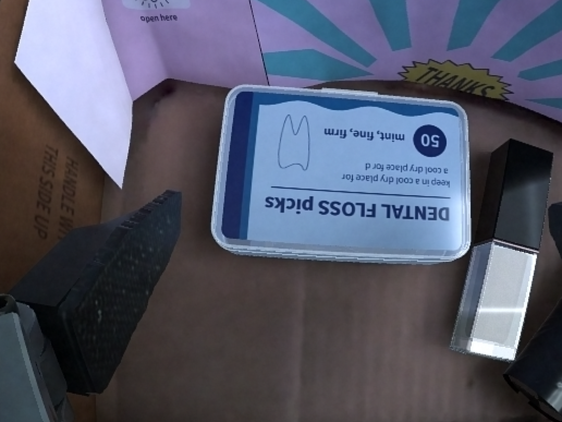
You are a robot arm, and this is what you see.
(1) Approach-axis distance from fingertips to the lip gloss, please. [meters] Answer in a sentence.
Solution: The gripper's remaining advance to be level with the lip gloss is 0.031 meters.
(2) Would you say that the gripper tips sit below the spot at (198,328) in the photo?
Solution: No.
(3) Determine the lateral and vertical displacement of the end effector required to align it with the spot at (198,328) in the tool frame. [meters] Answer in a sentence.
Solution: Aligning the claw with the spot at (198,328) in the gripper frame takes 0.059 meters to the left and 0.061 meters down.
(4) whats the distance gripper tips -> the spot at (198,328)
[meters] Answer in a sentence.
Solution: Measured from the fingertips, the spot at (198,328) is 0.087 meters away.
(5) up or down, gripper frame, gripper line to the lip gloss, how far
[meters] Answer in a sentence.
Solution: For the arm to point straight at the lip gloss, its up/down shift in the gripper's own frame is 0.025 meters down.
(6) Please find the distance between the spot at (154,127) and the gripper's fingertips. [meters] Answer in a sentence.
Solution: The gap between the jaw tips and the spot at (154,127) is about 0.101 meters.
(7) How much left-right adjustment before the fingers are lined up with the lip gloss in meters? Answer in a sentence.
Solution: The left/right displacement of the lip gloss relative to the tool tip is 0.058 meters to the right.
